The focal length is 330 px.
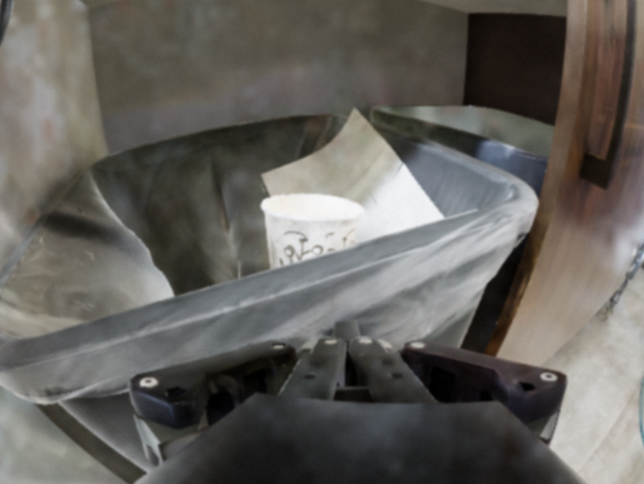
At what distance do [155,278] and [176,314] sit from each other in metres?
0.234

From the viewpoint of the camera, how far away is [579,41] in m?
0.173

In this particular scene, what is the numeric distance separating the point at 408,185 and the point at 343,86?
0.503 meters

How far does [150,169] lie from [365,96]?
54.3 cm

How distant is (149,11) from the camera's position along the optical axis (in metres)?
0.465

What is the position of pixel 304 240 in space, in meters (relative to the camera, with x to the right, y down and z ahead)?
(-0.013, -0.001, 0.250)

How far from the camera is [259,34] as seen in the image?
1.907ft

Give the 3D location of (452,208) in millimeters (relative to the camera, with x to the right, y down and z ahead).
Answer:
(122, -33, 290)

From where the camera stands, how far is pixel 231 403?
0.091m

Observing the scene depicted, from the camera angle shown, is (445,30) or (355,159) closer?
(355,159)

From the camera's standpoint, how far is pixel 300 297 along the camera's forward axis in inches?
5.11

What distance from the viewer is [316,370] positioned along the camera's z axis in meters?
0.080

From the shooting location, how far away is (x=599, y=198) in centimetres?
30.7

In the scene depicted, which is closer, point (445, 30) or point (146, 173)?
point (146, 173)

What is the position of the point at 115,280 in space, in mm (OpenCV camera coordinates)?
(-174, 31, 237)

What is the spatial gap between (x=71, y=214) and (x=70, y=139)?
0.188 m

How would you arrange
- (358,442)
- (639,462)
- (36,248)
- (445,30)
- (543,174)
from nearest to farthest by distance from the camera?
1. (358,442)
2. (36,248)
3. (543,174)
4. (639,462)
5. (445,30)

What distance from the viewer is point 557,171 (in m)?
0.237

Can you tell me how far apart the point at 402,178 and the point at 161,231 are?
35.0 centimetres

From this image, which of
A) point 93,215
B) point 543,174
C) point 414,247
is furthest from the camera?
point 543,174

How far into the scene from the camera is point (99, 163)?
0.374 metres

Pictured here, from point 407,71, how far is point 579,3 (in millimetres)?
651
